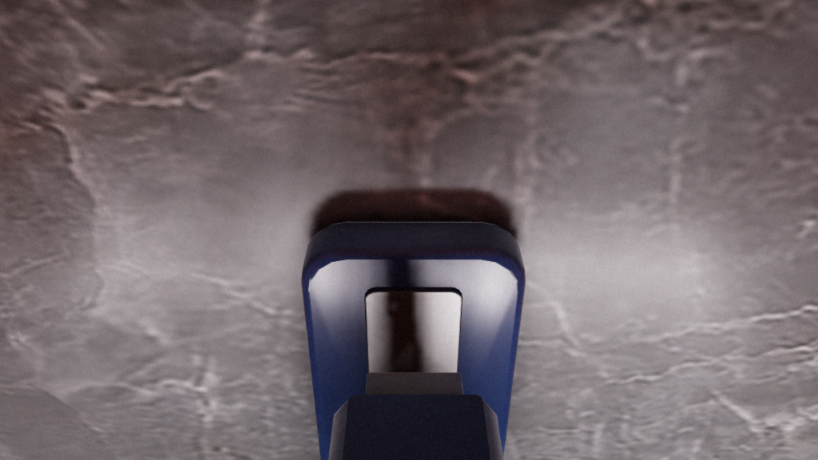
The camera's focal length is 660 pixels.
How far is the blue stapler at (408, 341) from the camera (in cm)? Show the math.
Physical size ≈ 3.6 cm
Opposite edges: (307, 341), (518, 341)
Apparent size = 518 − 307 = 211 px
Depth = focal length × physical size / apparent size = 660 × 3.6 / 211 = 11.3 cm
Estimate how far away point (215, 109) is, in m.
0.101
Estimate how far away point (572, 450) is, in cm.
14.5
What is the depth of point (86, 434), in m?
0.141
